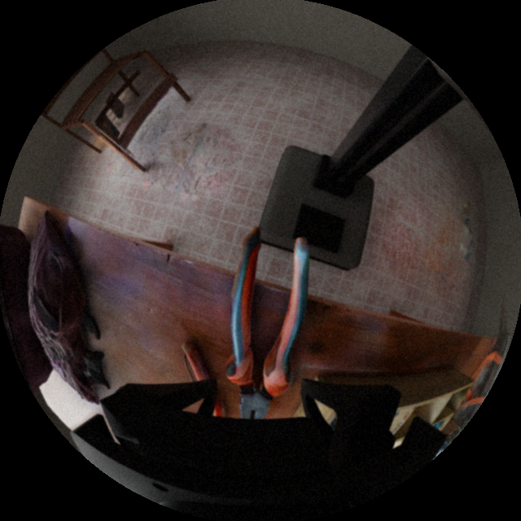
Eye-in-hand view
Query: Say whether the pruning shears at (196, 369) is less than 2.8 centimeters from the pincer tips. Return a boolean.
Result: false
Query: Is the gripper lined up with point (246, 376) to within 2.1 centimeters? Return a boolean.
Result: true
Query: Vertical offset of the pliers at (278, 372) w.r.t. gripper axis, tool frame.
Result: up: 0.8 centimeters
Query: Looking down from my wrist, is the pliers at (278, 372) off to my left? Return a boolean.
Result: false
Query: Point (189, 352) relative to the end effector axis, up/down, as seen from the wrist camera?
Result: up: 1.6 centimeters
